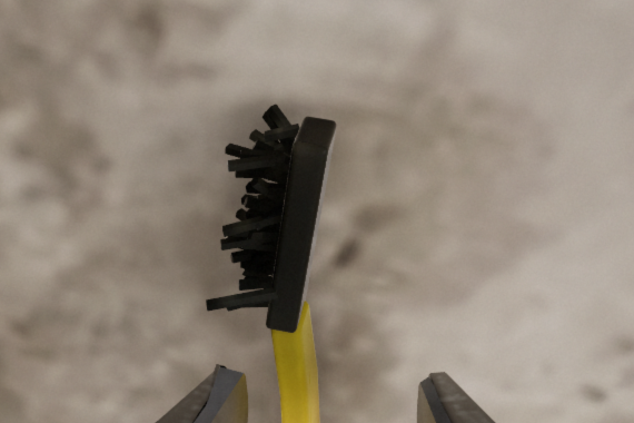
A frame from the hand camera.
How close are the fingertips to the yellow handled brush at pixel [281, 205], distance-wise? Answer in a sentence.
The separation between the fingertips and the yellow handled brush at pixel [281, 205] measures 32 millimeters.

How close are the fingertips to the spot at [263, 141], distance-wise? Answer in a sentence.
The separation between the fingertips and the spot at [263, 141] measures 40 millimeters.

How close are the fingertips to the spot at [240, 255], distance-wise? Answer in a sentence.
The separation between the fingertips and the spot at [240, 255] measures 25 millimeters.

